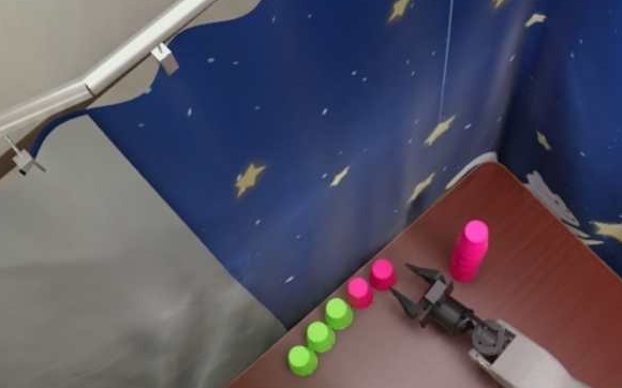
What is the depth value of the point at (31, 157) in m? The picture puts the point at (31, 157) at a depth of 0.67 m.
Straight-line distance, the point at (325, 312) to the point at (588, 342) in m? Measured in 3D, the distance from the point at (325, 312) to the point at (588, 342) is 0.55 m.
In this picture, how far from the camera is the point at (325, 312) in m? From the viewpoint of this photo, the point at (325, 312) is 1.77 m away.
